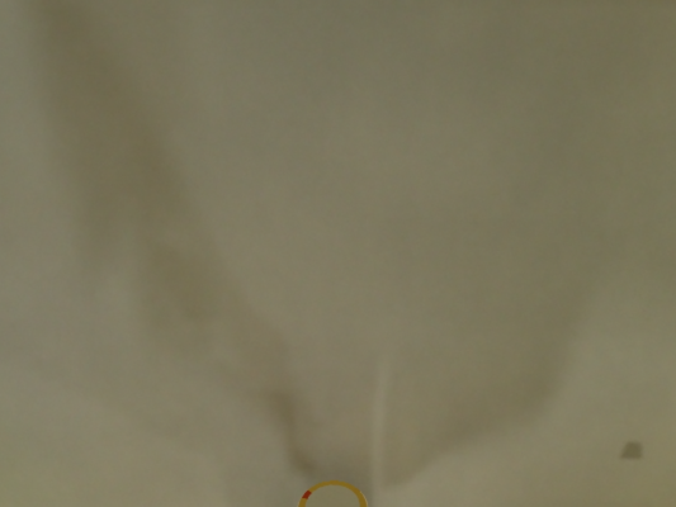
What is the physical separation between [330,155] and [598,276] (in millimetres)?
45

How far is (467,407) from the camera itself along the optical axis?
0.319 ft

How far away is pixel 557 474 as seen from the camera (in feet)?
0.330

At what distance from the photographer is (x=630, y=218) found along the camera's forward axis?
3.18 inches

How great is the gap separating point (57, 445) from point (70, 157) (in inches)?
2.33

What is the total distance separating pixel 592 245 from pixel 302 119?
47mm

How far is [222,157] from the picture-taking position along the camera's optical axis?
8.5cm

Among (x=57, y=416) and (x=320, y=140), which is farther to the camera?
(x=57, y=416)

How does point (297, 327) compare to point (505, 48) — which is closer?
point (505, 48)

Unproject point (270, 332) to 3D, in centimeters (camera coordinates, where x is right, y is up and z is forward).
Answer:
(-1.1, -1.3, 9.6)

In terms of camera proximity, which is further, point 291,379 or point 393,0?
point 291,379

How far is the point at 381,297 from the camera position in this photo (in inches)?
3.59

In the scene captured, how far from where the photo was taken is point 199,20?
3.07 inches

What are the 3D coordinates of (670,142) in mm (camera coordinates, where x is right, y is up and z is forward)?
(46, 15, 76)

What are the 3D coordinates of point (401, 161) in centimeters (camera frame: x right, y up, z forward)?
(0.9, 1.3, 8.2)

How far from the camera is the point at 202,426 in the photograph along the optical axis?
0.349 ft

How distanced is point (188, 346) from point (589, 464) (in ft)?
0.242

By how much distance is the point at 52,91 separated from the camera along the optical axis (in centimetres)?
8.5

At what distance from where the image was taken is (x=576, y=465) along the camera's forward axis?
0.099 meters

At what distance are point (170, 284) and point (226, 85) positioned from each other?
0.034 m

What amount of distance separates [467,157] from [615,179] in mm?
21
